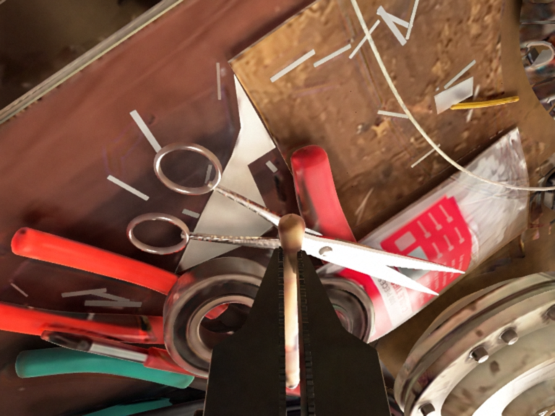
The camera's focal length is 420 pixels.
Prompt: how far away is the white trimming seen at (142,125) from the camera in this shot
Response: 16.7 cm

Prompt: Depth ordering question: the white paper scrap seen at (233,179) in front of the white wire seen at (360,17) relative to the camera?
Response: no

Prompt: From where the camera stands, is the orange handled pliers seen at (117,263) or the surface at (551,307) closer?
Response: the orange handled pliers seen at (117,263)

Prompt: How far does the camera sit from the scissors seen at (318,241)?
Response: 20.8 cm

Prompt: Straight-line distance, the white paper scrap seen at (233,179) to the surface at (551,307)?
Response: 21.3 cm

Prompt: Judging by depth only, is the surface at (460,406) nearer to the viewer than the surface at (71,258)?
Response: no

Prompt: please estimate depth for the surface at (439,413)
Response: 30.3 cm

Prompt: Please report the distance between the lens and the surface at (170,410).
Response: 24.4 cm

